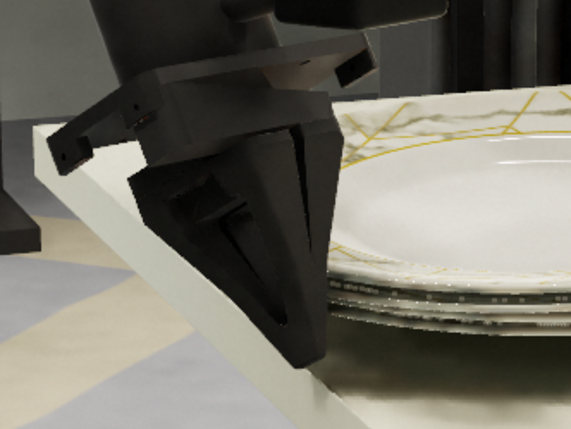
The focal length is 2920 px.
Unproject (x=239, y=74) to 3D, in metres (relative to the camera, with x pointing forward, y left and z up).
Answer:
(0.964, 0.015, 0.046)

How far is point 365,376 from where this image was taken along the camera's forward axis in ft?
3.277

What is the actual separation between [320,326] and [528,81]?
68.6 cm

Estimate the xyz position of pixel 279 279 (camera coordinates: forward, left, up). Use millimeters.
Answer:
(976, 2, -22)

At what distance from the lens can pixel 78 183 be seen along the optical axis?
1307 millimetres

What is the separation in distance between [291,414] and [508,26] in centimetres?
65.4

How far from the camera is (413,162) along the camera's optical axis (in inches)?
45.24

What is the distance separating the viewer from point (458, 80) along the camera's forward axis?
1.629 m

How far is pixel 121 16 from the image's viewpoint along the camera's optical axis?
0.982 meters

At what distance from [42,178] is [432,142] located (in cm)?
27.4

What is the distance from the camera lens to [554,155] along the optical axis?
3.794ft

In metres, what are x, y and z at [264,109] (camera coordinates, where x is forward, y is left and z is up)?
(0.967, 0.007, 0.035)

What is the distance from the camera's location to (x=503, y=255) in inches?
41.24

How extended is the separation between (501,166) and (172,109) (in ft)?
0.802

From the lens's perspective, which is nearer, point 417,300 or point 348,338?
point 417,300

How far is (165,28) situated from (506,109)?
25.1cm

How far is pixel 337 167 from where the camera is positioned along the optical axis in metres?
0.980

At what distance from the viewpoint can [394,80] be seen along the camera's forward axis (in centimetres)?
170.4

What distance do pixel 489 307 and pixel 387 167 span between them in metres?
0.187
